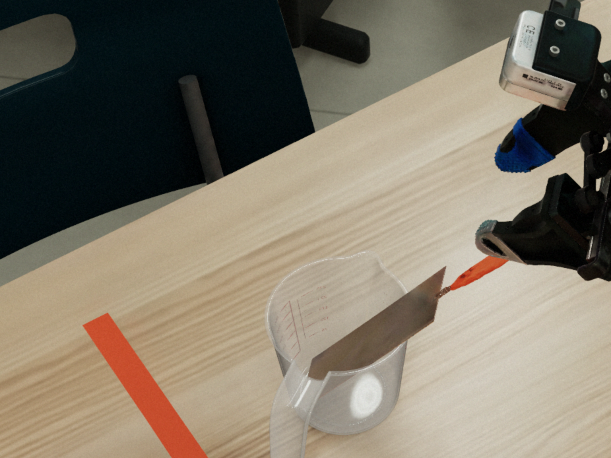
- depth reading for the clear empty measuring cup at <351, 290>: 131 centimetres
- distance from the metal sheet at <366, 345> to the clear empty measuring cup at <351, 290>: 5 centimetres
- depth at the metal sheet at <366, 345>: 128 centimetres
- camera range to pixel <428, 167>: 146 centimetres
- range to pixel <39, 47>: 263 centimetres
